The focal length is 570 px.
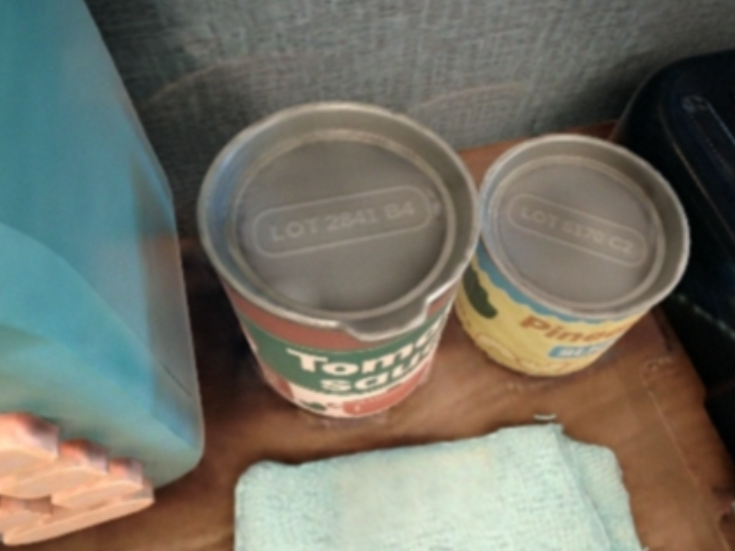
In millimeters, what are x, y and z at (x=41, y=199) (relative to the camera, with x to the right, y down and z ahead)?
(-46, -11, 86)

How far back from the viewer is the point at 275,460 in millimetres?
191

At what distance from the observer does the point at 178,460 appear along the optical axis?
15.8 cm

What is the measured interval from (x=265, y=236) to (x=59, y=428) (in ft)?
0.190

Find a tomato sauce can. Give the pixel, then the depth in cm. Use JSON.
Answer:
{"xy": [332, 247], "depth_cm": 14.0}

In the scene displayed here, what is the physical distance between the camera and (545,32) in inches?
8.22

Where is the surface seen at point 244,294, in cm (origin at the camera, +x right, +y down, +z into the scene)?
(-2.6, 0.4, 12.6)

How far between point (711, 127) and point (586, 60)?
5.8 centimetres

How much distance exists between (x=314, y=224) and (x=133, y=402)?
57 millimetres

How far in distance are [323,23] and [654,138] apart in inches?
4.96

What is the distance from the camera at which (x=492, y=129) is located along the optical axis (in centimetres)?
25.3

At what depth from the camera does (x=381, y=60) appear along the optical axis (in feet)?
0.662

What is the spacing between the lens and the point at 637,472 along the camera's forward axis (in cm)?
18.9

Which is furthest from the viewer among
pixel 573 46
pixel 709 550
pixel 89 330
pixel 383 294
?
pixel 573 46

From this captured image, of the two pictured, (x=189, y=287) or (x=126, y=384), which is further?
(x=189, y=287)

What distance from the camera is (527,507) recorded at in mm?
177

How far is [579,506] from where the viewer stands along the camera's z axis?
17.6cm

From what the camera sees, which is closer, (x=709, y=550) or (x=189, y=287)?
(x=709, y=550)
